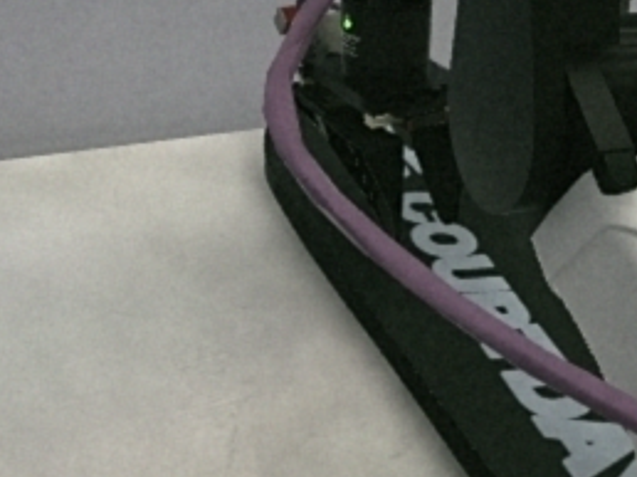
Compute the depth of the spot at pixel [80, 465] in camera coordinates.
~424 millimetres

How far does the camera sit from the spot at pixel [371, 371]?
~466 millimetres

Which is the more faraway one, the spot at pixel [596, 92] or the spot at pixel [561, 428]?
the spot at pixel [561, 428]

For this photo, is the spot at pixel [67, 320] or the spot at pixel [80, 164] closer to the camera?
the spot at pixel [67, 320]

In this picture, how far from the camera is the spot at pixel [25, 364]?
~497 millimetres

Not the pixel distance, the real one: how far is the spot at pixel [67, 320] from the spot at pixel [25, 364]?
~45 millimetres

